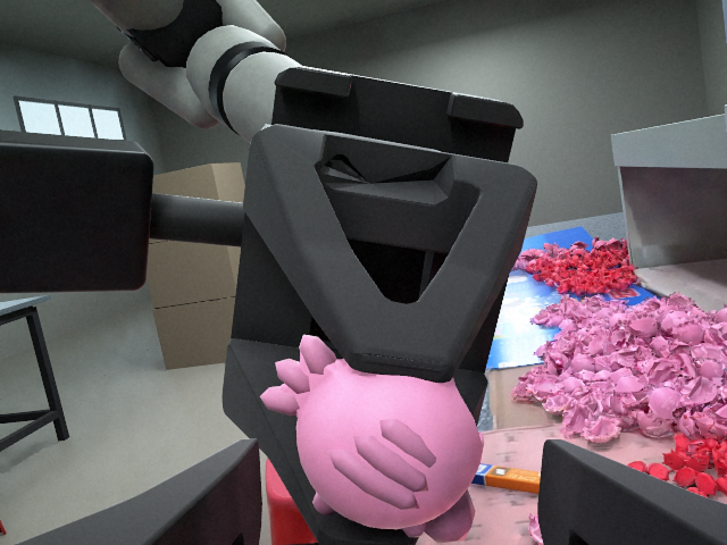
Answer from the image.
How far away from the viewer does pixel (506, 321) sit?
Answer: 110 cm.
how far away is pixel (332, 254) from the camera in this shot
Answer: 12 cm.
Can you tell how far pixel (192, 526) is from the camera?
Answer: 6 cm.
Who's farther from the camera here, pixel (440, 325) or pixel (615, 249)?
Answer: Pixel (615, 249).
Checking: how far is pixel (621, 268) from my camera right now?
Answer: 124 cm.
